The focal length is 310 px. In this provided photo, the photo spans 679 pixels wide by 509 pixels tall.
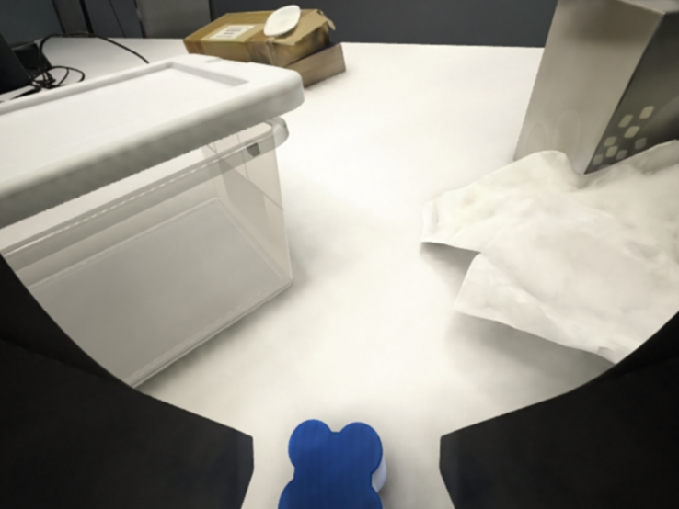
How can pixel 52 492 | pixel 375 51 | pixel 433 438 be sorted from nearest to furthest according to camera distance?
1. pixel 52 492
2. pixel 433 438
3. pixel 375 51

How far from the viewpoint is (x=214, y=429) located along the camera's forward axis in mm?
67

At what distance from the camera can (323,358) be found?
18.1cm

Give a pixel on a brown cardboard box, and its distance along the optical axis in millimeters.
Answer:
(235, 45), 510 millimeters

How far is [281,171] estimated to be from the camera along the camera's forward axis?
1.131 ft

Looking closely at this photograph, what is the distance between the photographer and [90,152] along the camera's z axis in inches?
4.35

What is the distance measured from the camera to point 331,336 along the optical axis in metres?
0.190

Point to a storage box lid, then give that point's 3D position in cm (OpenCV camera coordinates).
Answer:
[201, 106], at (-5.9, -6.4, 13.2)

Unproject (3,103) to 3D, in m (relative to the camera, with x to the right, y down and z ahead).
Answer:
(-0.239, -0.108, 0.217)

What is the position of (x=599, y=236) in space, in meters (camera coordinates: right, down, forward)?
(0.134, -0.009, 0.158)

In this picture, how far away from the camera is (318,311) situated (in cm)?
20.5

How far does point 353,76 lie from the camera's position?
21.60 inches

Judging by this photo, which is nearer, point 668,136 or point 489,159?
point 668,136

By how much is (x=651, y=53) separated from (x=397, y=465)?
0.226 m

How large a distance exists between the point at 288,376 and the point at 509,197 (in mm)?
174

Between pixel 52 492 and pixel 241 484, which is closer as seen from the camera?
pixel 52 492

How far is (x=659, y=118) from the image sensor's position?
0.164 meters

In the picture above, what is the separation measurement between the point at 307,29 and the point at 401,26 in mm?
1386

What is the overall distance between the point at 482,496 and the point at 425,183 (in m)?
0.259
